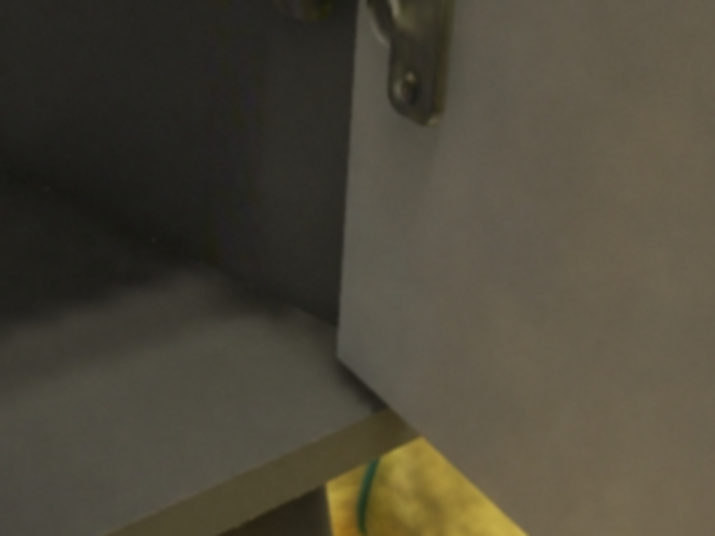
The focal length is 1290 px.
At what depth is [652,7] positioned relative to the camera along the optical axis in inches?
7.90

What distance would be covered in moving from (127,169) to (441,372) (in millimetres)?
163

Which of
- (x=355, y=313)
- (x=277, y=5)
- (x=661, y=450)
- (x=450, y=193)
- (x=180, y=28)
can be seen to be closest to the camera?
(x=661, y=450)

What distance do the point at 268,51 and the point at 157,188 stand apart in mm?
71

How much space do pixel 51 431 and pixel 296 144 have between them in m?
0.102

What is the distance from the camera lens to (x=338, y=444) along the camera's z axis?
0.299m

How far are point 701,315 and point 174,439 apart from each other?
0.133 meters

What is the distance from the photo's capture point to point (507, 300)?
24.8 centimetres

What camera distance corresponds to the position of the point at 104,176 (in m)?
0.409

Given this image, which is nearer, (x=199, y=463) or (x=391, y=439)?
(x=199, y=463)

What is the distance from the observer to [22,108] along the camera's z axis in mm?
435

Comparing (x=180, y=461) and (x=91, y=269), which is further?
(x=91, y=269)

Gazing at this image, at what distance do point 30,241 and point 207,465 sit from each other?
0.460 ft

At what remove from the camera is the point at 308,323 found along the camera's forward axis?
349mm

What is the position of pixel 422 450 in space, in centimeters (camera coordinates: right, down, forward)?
(2.1, 5.9, 41.5)

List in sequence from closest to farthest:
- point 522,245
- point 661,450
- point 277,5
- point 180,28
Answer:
point 661,450, point 522,245, point 277,5, point 180,28

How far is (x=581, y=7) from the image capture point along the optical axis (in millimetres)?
216

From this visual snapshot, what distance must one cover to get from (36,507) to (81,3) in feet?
0.619

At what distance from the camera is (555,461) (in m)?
0.240

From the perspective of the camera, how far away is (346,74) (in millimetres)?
322

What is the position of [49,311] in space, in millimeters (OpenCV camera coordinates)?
(-83, 12, 347)

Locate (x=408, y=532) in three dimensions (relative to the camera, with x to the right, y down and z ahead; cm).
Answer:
(1.6, 8.4, 41.1)
